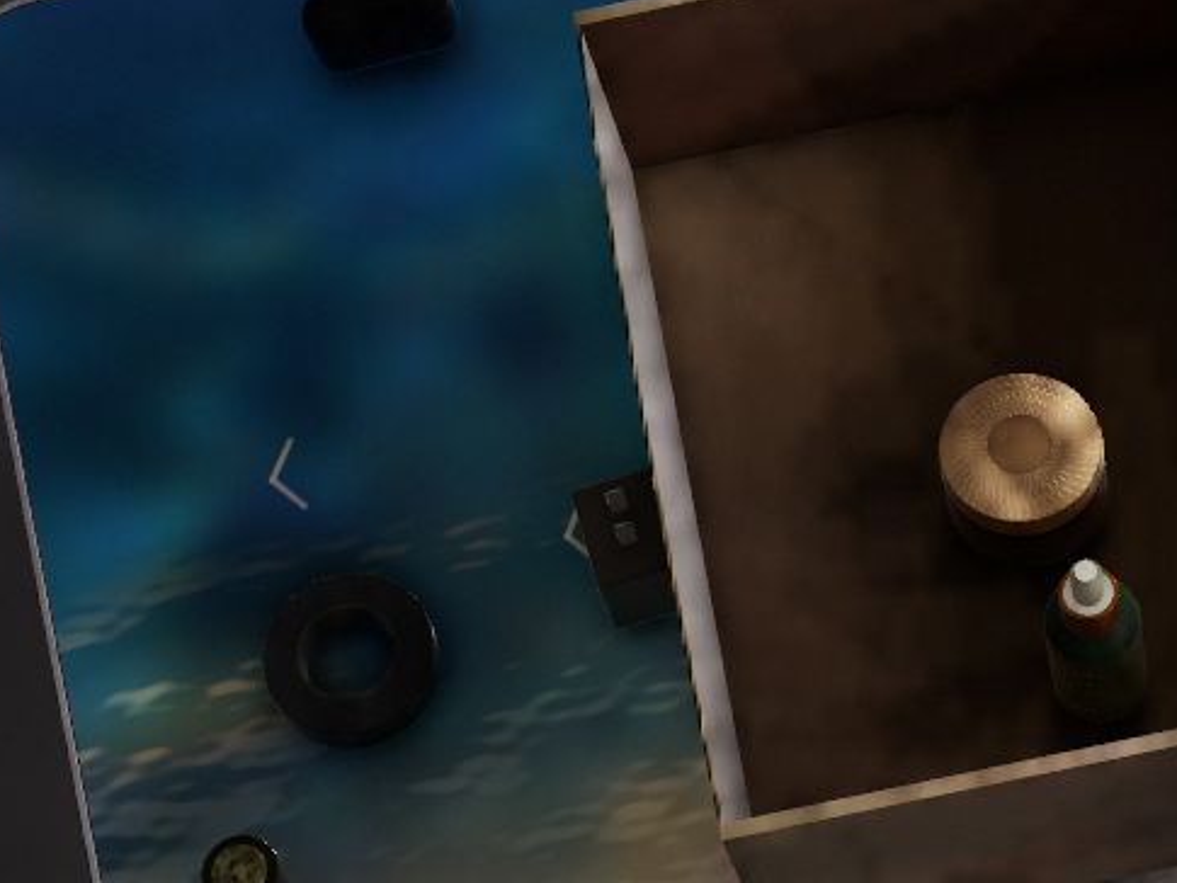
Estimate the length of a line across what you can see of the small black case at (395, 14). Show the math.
Actual size ≈ 5.4 cm
Opposite edges: (305, 37), (453, 0)
Size in the image = √((453 − 305)² + (37 − 0)²) = 153 px
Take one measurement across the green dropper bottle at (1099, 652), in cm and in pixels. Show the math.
Actual size ≈ 3.2 cm
Opposite edges: (1048, 659), (1145, 647)
Size in the image = √((1145 − 1048)² + (659 − 647)²) = 98 px
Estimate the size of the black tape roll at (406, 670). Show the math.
Actual size ≈ 6.1 cm
Opposite edges: (312, 582), (390, 738)
Size in the image = √((390 − 312)² + (738 − 582)²) = 174 px
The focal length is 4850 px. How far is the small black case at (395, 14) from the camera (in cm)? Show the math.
Depth = focal length × actual size ÷ size in the image = 4850 × 5.4 ÷ 153 = 171.2 cm
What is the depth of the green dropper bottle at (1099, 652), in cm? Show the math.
Depth = focal length × actual size ÷ size in the image = 4850 × 3.2 ÷ 98 = 158.4 cm
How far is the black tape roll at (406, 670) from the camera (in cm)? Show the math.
Depth = focal length × actual size ÷ size in the image = 4850 × 6.1 ÷ 174 = 170.0 cm
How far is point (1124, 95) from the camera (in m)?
1.712
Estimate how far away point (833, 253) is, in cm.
169.8
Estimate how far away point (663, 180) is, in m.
1.718
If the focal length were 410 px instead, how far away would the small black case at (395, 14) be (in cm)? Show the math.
Depth = focal length × actual size ÷ size in the image = 410 × 5.4 ÷ 153 = 14.5 cm
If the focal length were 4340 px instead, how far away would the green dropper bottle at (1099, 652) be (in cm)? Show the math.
Depth = focal length × actual size ÷ size in the image = 4340 × 3.2 ÷ 98 = 141.7 cm
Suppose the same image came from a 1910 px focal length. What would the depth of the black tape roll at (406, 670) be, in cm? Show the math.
Depth = focal length × actual size ÷ size in the image = 1910 × 6.1 ÷ 174 = 67.0 cm
